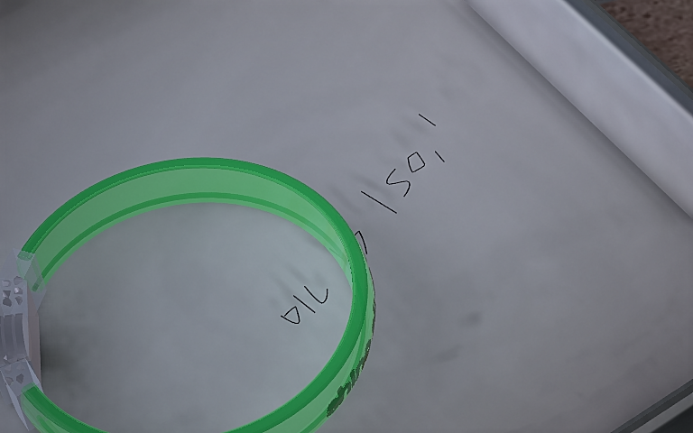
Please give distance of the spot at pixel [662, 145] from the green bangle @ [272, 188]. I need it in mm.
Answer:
86 mm
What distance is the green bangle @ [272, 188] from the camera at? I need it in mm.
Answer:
424 mm
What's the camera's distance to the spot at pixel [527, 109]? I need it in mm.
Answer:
448 mm
